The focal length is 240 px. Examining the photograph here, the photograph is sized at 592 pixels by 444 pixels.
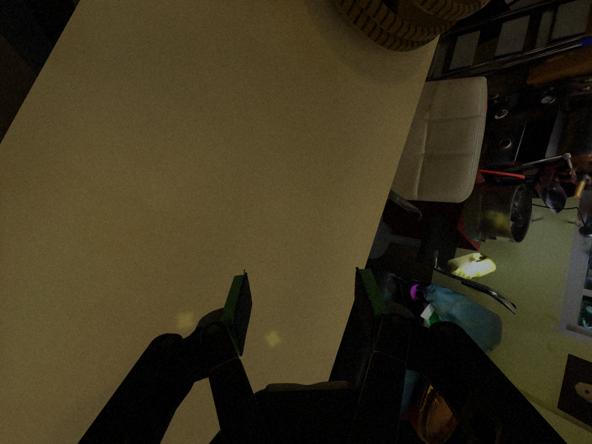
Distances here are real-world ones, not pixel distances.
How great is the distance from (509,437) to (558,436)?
1.3 cm

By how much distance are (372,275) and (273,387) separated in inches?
3.15

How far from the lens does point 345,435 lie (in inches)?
2.85

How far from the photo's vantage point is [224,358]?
0.094 metres

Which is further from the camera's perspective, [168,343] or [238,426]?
[168,343]

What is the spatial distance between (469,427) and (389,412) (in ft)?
0.135

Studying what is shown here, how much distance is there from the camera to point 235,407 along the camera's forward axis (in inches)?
2.94

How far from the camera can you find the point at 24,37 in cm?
54.1

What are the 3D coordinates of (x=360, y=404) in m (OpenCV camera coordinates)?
(0.020, 0.055, 0.074)

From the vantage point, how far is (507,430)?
6.9 centimetres

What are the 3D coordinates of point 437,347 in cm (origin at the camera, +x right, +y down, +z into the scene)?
(5.6, 5.0, 9.7)

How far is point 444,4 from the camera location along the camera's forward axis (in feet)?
1.313

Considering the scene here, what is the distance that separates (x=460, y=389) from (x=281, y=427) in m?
0.077

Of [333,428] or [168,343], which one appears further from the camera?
[168,343]

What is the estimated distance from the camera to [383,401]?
2.91 inches

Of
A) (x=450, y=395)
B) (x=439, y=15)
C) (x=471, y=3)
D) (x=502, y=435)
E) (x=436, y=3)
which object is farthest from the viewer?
(x=471, y=3)

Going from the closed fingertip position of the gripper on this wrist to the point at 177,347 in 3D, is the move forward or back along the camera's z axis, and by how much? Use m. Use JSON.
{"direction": "back", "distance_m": 0.058}

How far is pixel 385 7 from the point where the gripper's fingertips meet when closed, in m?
0.501

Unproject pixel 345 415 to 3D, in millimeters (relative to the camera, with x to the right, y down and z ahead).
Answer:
(16, 61, 77)

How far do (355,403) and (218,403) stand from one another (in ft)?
0.148

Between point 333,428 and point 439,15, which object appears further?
point 439,15

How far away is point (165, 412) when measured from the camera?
9.9 cm

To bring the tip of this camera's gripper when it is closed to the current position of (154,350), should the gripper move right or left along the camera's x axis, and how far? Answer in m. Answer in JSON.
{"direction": "left", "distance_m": 0.062}

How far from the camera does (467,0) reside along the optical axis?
1.582 ft

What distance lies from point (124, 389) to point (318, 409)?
2.65 inches

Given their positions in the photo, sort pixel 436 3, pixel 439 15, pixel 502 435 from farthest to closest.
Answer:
1. pixel 439 15
2. pixel 436 3
3. pixel 502 435

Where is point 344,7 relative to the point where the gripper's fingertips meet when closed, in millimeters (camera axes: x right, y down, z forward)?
(82, -419, 275)
